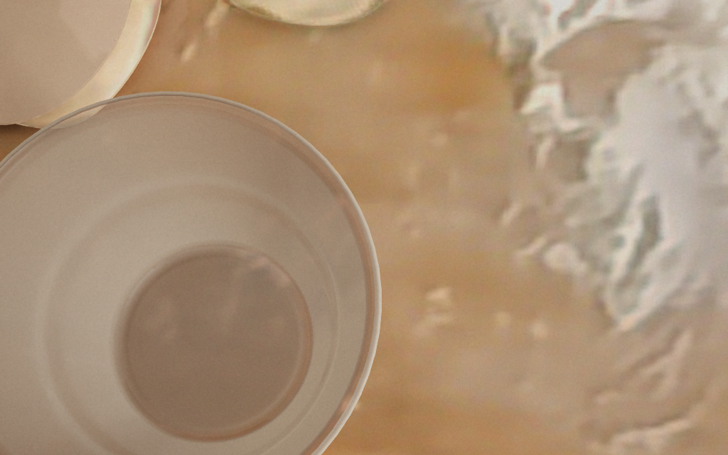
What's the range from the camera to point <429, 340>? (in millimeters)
217 mm

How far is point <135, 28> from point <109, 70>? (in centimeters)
1.4 cm

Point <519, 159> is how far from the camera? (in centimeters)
22.9 cm

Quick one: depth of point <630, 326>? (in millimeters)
220 mm

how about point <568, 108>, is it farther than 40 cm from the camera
no

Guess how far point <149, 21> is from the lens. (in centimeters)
23.0 cm

